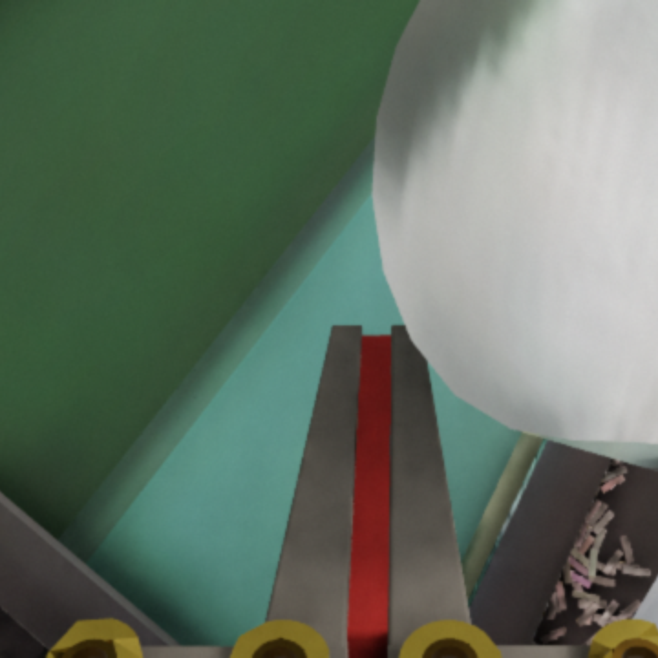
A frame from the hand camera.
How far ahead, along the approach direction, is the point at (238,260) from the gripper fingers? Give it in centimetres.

about 15.5 centimetres

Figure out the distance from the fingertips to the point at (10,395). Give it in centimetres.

about 19.7 centimetres

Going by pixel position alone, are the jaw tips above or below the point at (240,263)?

below

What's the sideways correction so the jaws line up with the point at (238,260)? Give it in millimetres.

left 50 millimetres

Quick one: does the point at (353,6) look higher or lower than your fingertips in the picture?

higher

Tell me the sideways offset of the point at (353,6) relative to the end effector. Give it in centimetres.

left 1.3 centimetres

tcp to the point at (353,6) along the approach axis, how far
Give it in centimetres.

about 23.5 centimetres

